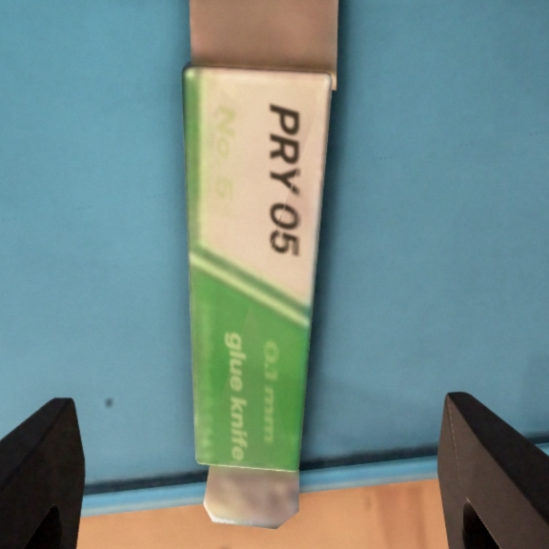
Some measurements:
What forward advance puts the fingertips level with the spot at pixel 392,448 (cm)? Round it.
~4 cm.

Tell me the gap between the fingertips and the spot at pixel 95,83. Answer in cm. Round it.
~6 cm.

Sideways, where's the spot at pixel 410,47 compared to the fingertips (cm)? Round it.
Right: 2 cm.

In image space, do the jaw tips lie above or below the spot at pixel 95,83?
Below.

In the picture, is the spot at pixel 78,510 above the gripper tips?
No.

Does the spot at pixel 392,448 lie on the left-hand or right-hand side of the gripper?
Right.

